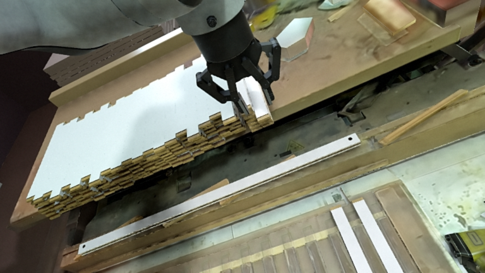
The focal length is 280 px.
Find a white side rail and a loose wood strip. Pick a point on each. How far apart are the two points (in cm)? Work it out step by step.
White side rail: pixel (302, 163), depth ≈ 56.1 cm
Loose wood strip: pixel (451, 99), depth ≈ 53.8 cm
Offset across the image ≈ 30.9 cm
Depth offset = 56.1 − 53.8 = 2.3 cm
Total distance = √(offset across the image² + depth offset²) = √(30.9² + 2.3²) = 31.0 cm
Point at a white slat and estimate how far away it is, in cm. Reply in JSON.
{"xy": [262, 114], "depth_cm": 50.2}
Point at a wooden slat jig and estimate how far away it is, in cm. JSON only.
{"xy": [412, 241], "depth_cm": 47.8}
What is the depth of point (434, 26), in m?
0.538
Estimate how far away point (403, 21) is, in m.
0.524
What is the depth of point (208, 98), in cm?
56.3
